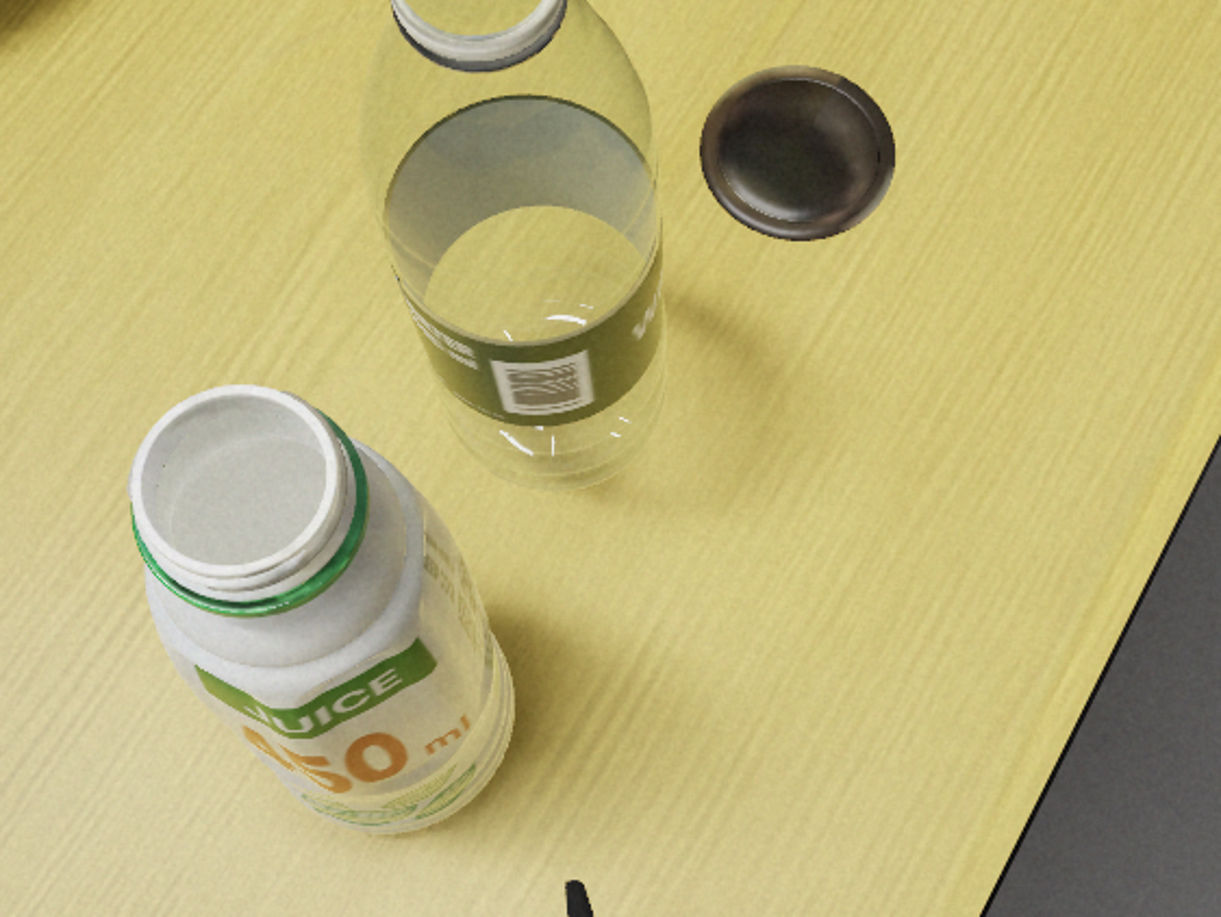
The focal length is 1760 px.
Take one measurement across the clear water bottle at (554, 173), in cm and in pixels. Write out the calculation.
Real size ≈ 6.0 cm
Edges: (367, 198), (660, 159)
Apparent size = √((660 − 367)² + (198 − 159)²) = 296 px
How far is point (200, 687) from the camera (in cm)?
35.8
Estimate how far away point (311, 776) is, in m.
0.40
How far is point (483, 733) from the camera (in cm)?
44.4
